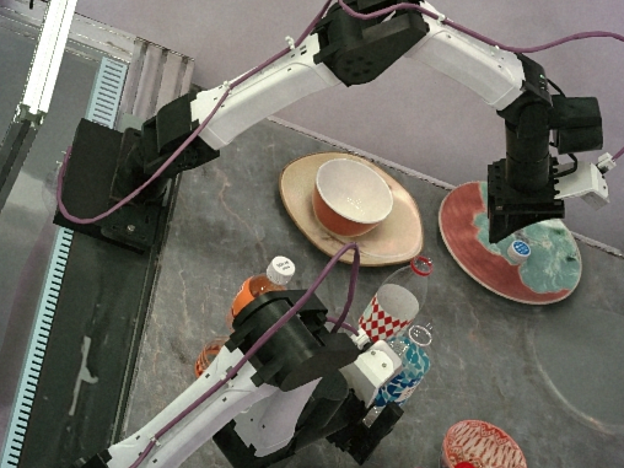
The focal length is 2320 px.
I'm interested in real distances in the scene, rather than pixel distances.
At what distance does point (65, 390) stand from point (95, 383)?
0.042 meters

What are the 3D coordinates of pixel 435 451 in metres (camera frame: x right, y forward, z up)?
(0.157, 2.956, -0.277)

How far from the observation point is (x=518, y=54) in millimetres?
2943

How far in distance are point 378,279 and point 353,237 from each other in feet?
0.234

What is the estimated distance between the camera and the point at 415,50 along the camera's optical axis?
111.67 inches

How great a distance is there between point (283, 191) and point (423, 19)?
16.12 inches

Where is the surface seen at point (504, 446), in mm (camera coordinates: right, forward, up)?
(244, 2946, -270)

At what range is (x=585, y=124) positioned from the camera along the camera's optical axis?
9.801ft

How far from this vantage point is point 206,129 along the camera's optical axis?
290.7cm

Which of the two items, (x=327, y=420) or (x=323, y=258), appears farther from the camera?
(x=323, y=258)

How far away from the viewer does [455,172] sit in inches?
132.53

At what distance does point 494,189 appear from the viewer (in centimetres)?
307.0

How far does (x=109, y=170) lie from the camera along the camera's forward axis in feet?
9.917

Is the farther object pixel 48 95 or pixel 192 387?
pixel 192 387

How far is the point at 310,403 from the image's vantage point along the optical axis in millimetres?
2660

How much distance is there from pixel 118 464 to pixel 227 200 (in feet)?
2.239

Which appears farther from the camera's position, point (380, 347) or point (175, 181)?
point (175, 181)
